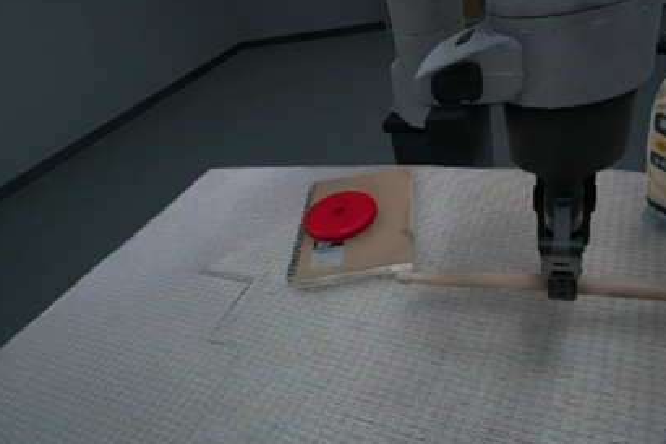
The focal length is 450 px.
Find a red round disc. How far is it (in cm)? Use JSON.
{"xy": [350, 219], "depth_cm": 55.2}
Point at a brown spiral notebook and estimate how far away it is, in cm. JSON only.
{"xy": [368, 248], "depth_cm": 52.6}
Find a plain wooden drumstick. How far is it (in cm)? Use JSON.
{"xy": [538, 284], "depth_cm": 37.3}
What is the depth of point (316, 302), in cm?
49.5
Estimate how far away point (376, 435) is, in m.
0.361
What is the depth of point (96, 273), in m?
0.640
